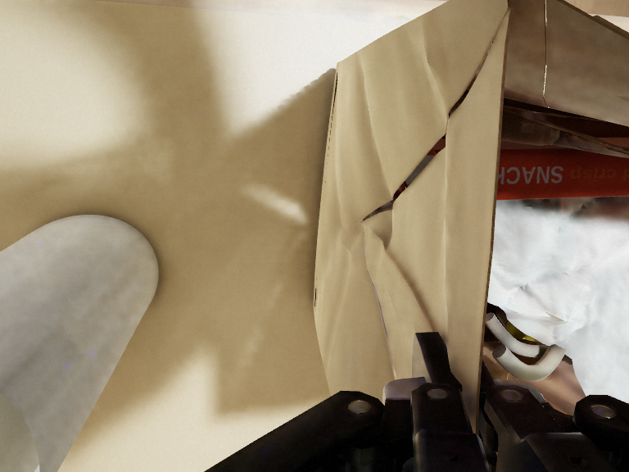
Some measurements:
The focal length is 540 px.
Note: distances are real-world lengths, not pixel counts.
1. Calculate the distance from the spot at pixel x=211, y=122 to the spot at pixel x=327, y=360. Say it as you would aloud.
Two hundred twenty-nine millimetres.
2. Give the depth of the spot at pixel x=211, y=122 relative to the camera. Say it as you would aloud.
Four hundred seventy-three millimetres.
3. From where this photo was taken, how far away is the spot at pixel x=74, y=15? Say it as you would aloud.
Four hundred forty-five millimetres.
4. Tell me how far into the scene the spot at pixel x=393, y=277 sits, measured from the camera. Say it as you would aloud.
Two hundred forty-seven millimetres.
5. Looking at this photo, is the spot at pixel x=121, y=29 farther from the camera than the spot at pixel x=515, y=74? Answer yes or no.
Yes.
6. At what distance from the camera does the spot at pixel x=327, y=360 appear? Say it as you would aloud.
Three hundred eighty-three millimetres.
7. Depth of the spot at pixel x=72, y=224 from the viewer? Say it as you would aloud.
Four hundred forty millimetres.
